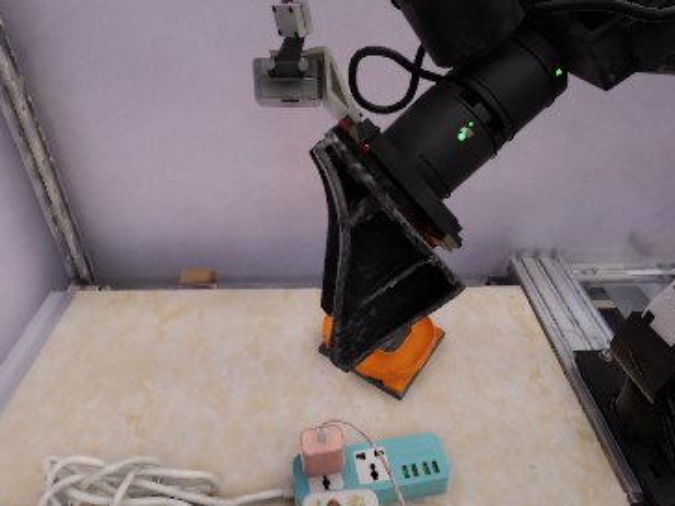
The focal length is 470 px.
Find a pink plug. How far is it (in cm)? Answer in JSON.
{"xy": [325, 449], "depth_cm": 45.9}
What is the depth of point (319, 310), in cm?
71.3
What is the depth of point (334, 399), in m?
0.59
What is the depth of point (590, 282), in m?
0.76
